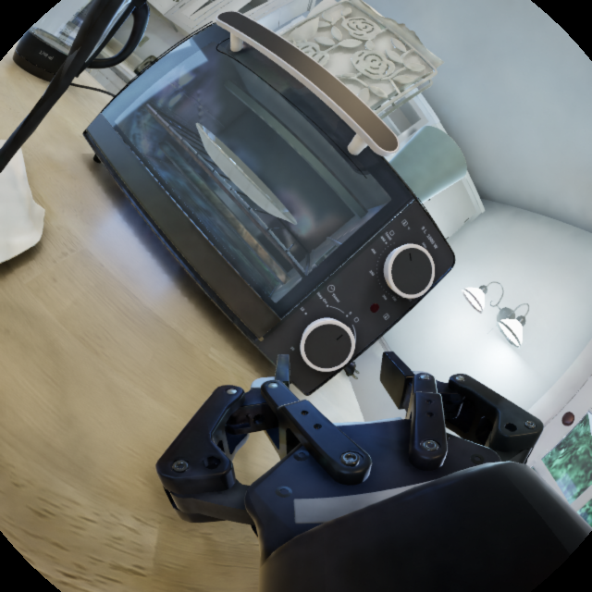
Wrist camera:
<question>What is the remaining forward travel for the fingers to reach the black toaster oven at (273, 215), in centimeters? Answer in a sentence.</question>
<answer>The approach depth from the fingertips to the black toaster oven at (273, 215) is about 4.8 centimeters.</answer>
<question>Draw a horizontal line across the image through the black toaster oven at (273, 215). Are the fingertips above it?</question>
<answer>No.</answer>
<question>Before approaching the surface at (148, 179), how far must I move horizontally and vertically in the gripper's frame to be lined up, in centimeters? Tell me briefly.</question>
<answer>Go 15.1 centimeters left and 14.0 centimeters up.</answer>
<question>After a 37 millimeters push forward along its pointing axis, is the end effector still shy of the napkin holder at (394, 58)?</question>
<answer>Yes</answer>
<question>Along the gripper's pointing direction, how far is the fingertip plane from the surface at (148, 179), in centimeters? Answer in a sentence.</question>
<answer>The forward distance from the fingertips along the approach axis to the surface at (148, 179) is 4.6 centimeters.</answer>
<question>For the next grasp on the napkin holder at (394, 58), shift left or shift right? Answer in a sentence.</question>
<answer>Relative to my fingers, the napkin holder at (394, 58) is on my right.</answer>
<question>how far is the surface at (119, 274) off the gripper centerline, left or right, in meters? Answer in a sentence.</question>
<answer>Measured sideways from the fingers, the position of the surface at (119, 274) is 0.153 meters left.</answer>
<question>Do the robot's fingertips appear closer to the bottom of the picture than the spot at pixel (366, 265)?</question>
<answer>Yes.</answer>
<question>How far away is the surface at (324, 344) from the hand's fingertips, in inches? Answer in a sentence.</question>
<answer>From the end effector fingertips to the surface at (324, 344) it is 1.2 inches.</answer>
